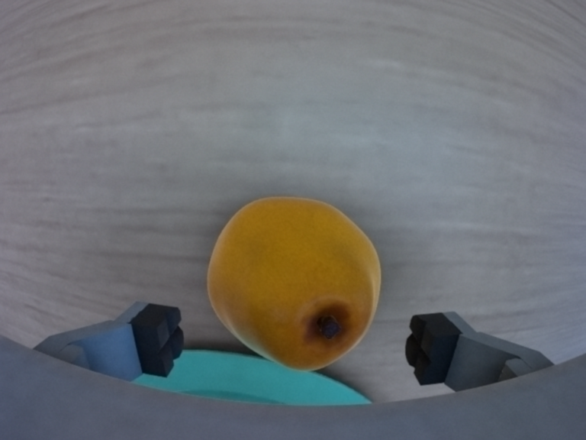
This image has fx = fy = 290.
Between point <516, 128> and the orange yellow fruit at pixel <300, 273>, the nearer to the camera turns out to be the orange yellow fruit at pixel <300, 273>.
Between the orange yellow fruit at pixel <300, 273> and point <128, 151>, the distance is 13cm.
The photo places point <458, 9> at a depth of 13cm.
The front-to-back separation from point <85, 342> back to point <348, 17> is 8cm.
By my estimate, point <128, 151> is 14cm from the camera.
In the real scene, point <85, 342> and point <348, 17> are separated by 18cm, point to point.
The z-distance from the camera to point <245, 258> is 9cm.
